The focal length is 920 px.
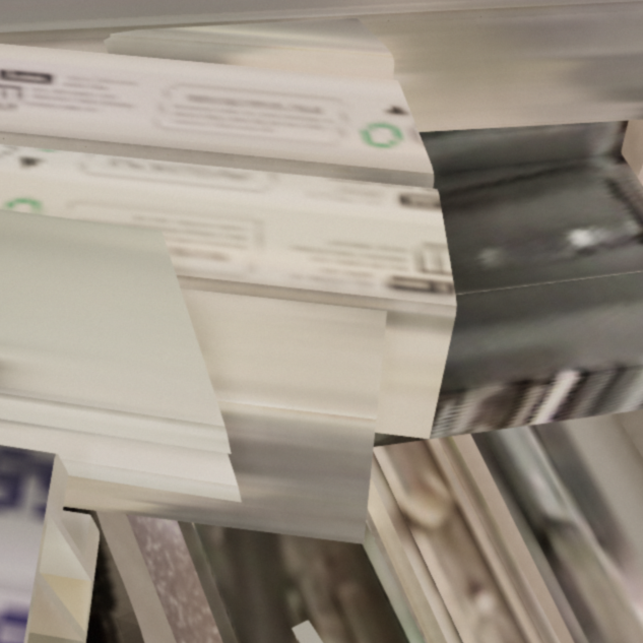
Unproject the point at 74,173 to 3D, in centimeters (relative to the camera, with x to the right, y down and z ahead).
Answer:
(-7.0, -4.2, 26.0)

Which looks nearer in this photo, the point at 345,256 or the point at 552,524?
the point at 345,256

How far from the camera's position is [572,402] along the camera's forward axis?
42.9 cm

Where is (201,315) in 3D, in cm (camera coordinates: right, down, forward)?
(-3.0, -0.2, 23.4)

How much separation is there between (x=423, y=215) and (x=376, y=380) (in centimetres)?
5.4

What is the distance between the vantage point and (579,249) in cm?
47.6

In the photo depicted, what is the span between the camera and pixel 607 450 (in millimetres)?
602

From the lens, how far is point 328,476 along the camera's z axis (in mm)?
245

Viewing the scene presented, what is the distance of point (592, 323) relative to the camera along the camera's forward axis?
42.3 centimetres

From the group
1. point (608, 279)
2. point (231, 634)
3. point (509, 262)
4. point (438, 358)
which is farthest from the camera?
point (231, 634)

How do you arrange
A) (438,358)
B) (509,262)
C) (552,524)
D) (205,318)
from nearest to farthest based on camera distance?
1. (205,318)
2. (438,358)
3. (509,262)
4. (552,524)

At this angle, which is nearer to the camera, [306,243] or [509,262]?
[306,243]

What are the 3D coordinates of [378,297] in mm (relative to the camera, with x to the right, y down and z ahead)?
(15, -6, 238)

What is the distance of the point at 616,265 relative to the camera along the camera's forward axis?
47.0 centimetres

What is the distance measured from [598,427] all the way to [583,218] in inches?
7.19

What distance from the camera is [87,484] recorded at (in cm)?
27.0

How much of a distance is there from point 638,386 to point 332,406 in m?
0.253

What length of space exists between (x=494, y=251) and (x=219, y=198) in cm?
25.0

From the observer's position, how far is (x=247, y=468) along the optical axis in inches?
9.73

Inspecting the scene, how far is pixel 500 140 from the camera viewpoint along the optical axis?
0.495 metres

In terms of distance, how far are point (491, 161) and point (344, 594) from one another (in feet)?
0.887

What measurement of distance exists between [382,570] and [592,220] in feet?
0.794

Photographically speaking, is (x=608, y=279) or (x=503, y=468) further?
(x=503, y=468)
